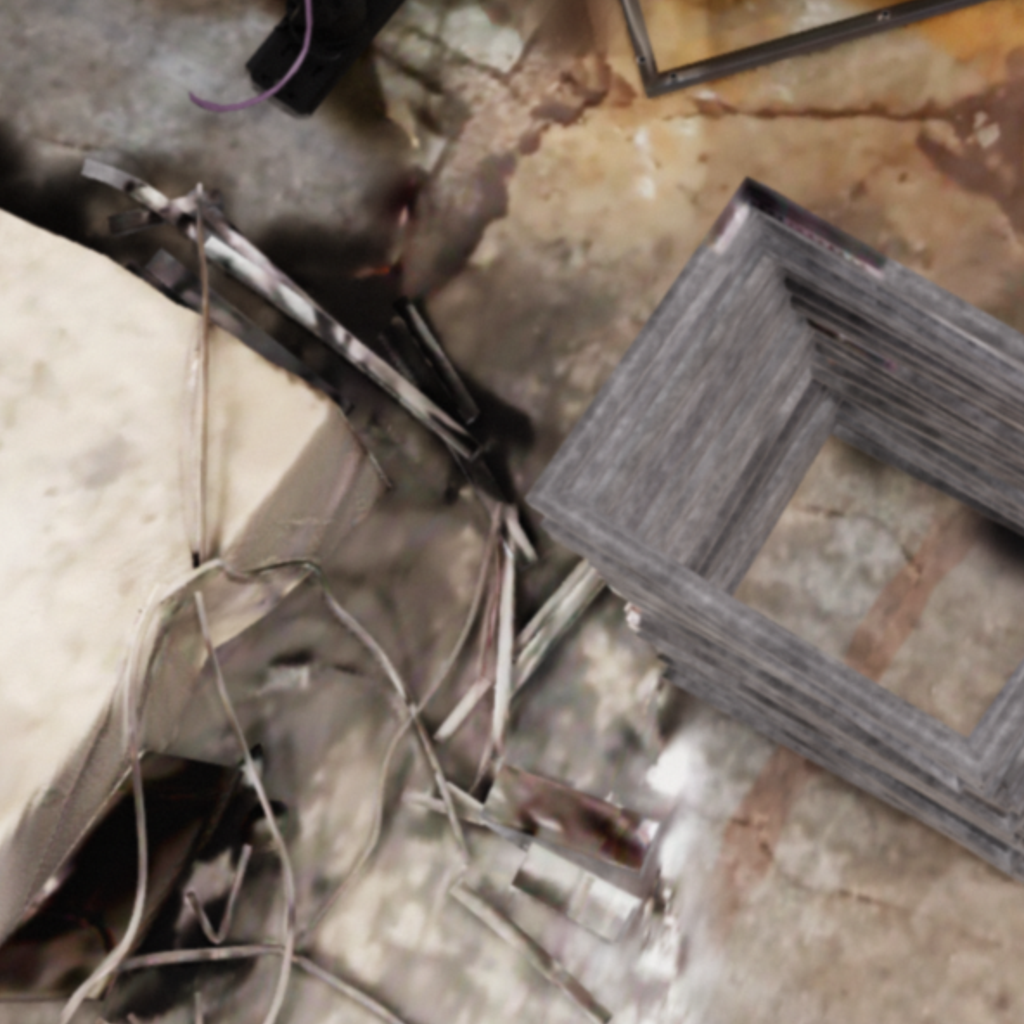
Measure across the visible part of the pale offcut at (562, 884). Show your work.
True size ≈ 11.4 cm
Opposite edges: (522, 862), (631, 922)
Size in the image = √((631 - 522)² + (922 - 862)²) = 124 px
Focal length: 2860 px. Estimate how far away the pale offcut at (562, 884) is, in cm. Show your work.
Depth = focal length × true size / size in the image = 2860 × 11.4 / 124 = 262.9 cm
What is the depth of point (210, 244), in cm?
275.7
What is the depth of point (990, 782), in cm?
208.4
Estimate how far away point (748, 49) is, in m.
2.745
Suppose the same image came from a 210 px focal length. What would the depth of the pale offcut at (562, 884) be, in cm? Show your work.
Depth = focal length × true size / size in the image = 210 × 11.4 / 124 = 19.3 cm
